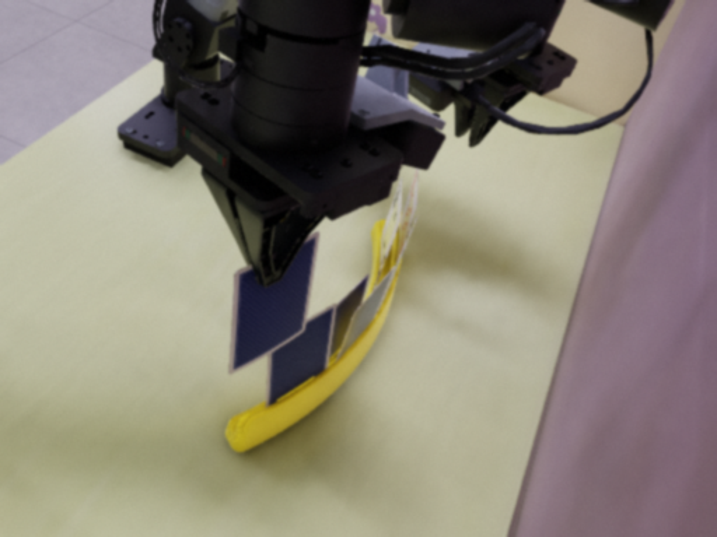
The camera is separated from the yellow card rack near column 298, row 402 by 56.1 cm.
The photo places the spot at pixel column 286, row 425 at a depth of 57.3 cm.
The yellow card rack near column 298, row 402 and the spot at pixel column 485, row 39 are 35.2 cm apart.
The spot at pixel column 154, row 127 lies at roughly 77.3 cm from the camera.
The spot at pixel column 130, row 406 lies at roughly 56.8 cm from the camera.
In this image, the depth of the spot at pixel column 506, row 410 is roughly 62.6 cm.
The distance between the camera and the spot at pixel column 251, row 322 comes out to 41.6 cm.
